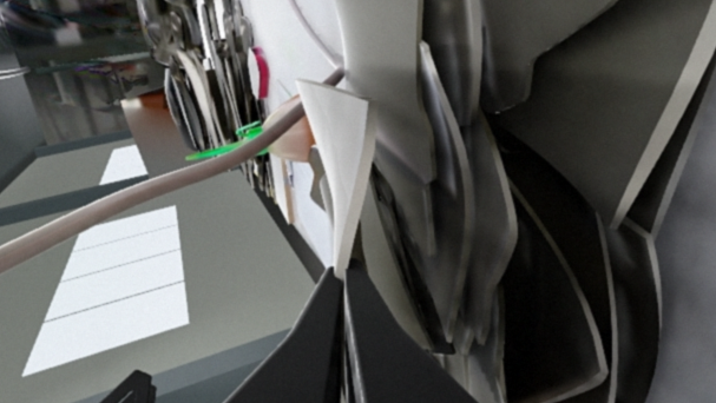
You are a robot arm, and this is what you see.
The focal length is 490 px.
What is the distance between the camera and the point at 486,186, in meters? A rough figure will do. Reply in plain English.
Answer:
The distance from the camera to the point at 486,186 is 0.17 metres.
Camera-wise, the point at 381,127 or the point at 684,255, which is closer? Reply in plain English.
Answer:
Of the two, the point at 381,127 and the point at 684,255, the one nearest the camera is the point at 684,255.
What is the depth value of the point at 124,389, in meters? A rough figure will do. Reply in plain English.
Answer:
The point at 124,389 is at a depth of 0.38 metres.
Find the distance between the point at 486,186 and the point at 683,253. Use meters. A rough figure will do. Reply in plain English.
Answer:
distance from the point at 486,186 to the point at 683,253 is roughly 0.07 metres
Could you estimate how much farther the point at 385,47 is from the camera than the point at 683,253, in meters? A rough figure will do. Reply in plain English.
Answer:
The depth offset of the point at 385,47 relative to the point at 683,253 is 0.04 metres.
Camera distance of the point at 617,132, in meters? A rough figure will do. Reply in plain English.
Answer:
The camera sees the point at 617,132 at a depth of 0.13 metres.
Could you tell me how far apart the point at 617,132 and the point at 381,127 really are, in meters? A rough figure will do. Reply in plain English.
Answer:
The point at 617,132 and the point at 381,127 sit about 0.13 metres from each other.
